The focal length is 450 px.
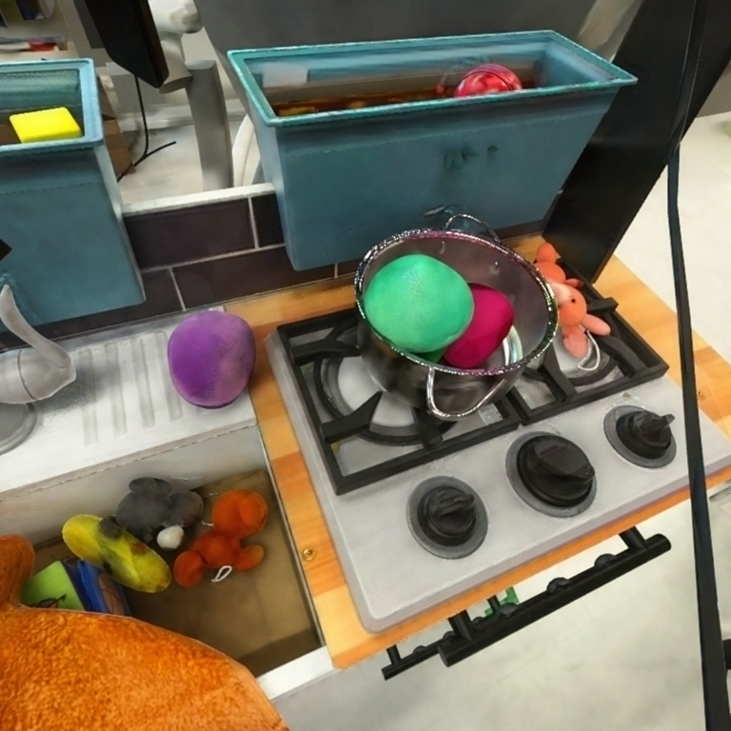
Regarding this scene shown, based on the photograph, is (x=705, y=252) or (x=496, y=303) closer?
(x=496, y=303)

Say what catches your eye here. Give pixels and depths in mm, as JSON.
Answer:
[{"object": "gray plush toy", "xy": [143, 516], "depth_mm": 321}, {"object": "coral plush toy", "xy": [571, 306], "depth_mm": 335}, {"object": "green ball", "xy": [401, 303], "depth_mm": 242}, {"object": "purple toy", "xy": [197, 353], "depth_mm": 285}]

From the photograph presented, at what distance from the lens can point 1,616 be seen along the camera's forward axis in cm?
22.4

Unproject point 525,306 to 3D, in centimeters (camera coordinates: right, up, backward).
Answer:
(11.2, 4.1, -31.2)

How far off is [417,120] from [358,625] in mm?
299

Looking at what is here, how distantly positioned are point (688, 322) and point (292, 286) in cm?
30.4

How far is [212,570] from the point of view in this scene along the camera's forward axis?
0.340 meters

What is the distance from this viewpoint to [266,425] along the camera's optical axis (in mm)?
319

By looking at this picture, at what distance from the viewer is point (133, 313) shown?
1.155ft

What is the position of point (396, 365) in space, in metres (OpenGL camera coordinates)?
(0.018, 0.000, -0.266)

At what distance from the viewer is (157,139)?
159.7 centimetres

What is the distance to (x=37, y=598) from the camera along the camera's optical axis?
25.8 cm

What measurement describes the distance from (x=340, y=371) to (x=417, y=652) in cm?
45.8

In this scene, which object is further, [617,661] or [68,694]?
[617,661]

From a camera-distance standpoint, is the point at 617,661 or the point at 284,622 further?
the point at 617,661

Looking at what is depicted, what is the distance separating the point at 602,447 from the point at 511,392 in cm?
7.2

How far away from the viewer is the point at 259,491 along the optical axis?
0.382 m

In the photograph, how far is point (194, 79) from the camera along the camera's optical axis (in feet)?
1.770
